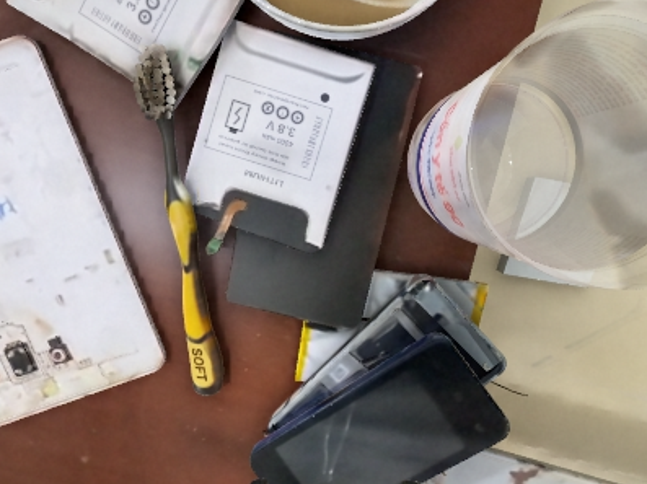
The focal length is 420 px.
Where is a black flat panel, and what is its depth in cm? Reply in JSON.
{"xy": [302, 287], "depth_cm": 21.6}
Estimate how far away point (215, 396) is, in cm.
23.1
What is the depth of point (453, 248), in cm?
22.4
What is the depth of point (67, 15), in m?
0.197
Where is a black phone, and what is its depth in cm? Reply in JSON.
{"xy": [305, 476], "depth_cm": 20.8}
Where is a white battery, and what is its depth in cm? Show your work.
Pixel: (274, 175)
Endpoints: (246, 231), (303, 40)
Size in pixels = sqrt((303 - 246)^2 + (231 - 40)^2) = 199 px
Actual size ≈ 9.6 cm
Depth = focal length * actual size / size in pixels = 420 * 9.6 / 199 = 20.3 cm
